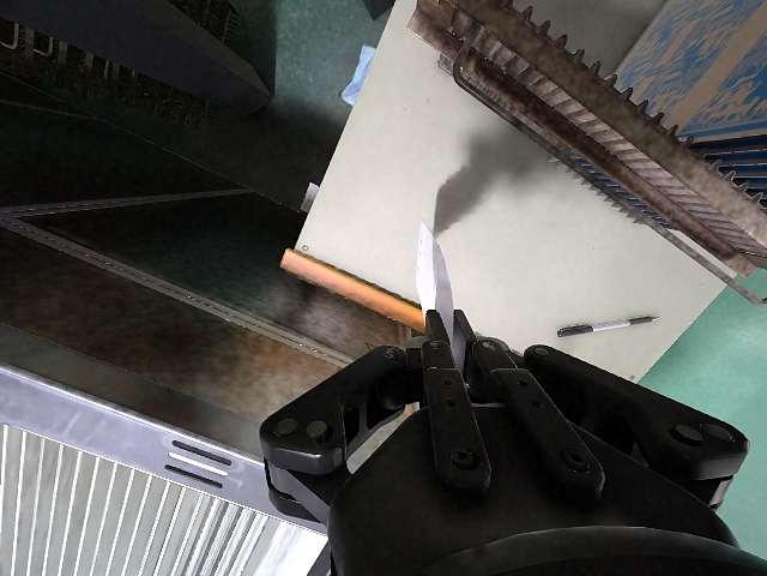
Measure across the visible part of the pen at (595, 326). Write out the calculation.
Actual size ≈ 15.6 cm
Edges: (557, 333), (659, 317)
Size in pixels = sqrt((659 - 557)^2 + (333 - 317)^2) = 103 px
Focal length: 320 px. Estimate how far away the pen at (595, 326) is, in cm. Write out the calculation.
Depth = focal length * actual size / size in pixels = 320 * 15.6 / 103 = 48.5 cm
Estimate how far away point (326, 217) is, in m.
0.459
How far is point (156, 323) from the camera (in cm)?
35.5
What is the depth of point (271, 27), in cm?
106.1
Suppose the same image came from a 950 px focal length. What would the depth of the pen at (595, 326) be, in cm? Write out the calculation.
Depth = focal length * actual size / size in pixels = 950 * 15.6 / 103 = 143.9 cm
